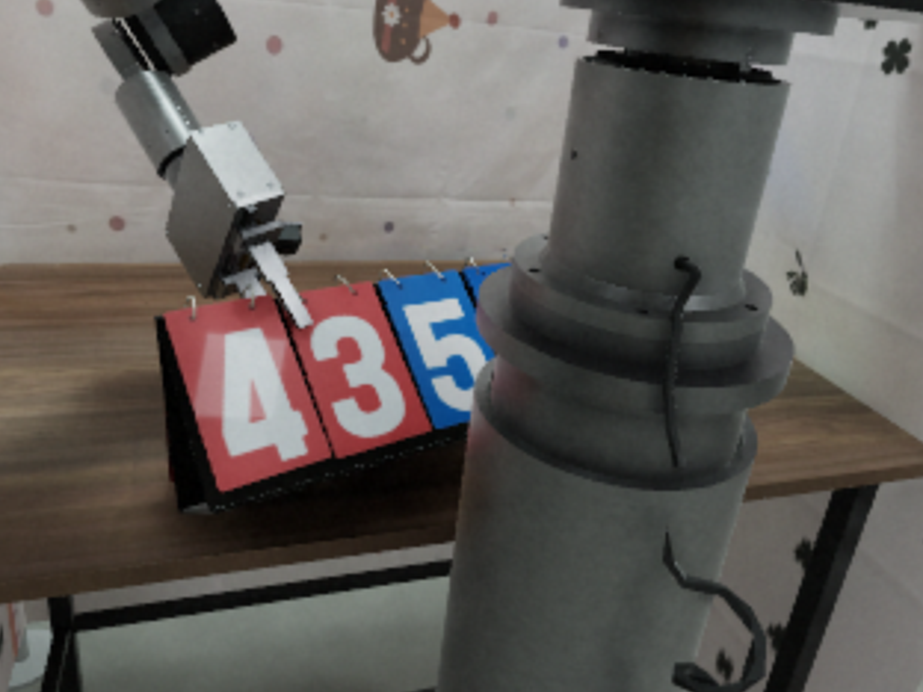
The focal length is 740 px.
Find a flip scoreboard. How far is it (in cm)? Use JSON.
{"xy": [409, 332], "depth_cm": 61.7}
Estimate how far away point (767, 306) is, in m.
0.36
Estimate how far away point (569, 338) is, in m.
0.35
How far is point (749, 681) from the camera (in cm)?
32.3
